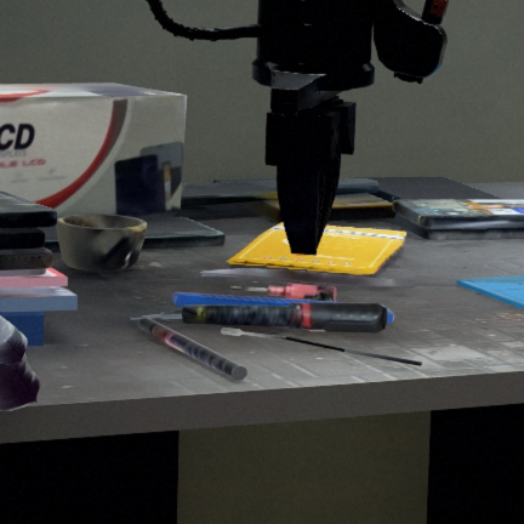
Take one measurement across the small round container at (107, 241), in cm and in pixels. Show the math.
Real span ≈ 5.3 cm
Edges: (58, 241), (142, 241)
Apparent span = 142 − 58 = 84 px
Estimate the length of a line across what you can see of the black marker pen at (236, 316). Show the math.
Real span ≈ 7.3 cm
Edges: (181, 316), (306, 316)
Apparent span = 306 − 181 = 125 px
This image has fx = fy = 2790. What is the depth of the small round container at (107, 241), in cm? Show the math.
Depth = focal length × real span / apparent span = 2790 × 5.3 / 84 = 176.0 cm
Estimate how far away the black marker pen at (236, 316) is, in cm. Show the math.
Depth = focal length × real span / apparent span = 2790 × 7.3 / 125 = 162.9 cm
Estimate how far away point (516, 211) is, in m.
1.955
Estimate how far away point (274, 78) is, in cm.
161.5
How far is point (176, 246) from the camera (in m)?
1.845
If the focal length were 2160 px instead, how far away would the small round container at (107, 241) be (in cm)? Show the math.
Depth = focal length × real span / apparent span = 2160 × 5.3 / 84 = 136.3 cm
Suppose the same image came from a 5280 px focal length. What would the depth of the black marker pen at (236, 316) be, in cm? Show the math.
Depth = focal length × real span / apparent span = 5280 × 7.3 / 125 = 308.4 cm
